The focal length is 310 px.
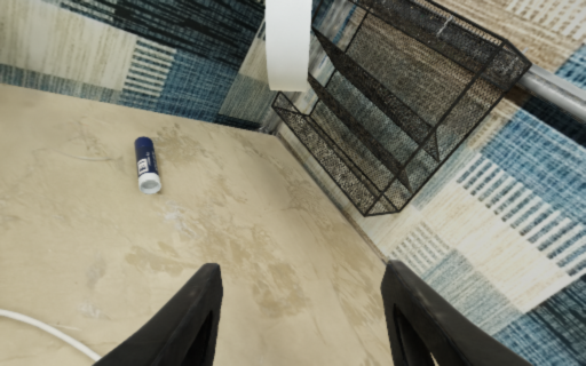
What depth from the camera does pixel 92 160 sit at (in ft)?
1.284

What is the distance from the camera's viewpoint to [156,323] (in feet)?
0.221

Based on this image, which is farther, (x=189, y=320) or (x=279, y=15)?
(x=279, y=15)

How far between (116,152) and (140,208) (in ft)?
0.356

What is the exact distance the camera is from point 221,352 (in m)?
0.290

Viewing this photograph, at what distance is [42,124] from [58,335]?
11.40 inches

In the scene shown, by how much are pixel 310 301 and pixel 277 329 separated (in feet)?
0.236

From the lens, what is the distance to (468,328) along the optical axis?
64 mm

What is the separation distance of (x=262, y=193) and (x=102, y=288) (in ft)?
0.966

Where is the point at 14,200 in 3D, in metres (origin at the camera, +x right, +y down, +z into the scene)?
(-0.270, 0.017, 0.299)

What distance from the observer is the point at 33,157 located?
350 mm

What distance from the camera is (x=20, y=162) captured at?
1.099 feet

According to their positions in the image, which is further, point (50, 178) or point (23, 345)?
point (50, 178)

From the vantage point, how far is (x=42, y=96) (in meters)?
0.438

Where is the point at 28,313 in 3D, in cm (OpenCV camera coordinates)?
(-20.3, 10.0, 23.7)

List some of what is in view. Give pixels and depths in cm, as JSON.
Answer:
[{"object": "white shoelace", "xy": [68, 340], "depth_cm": 23.3}, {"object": "black mesh shelf organizer", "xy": [371, 87], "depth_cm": 53.4}]

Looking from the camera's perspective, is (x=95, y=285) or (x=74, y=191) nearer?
(x=95, y=285)

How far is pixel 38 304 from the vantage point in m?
0.245
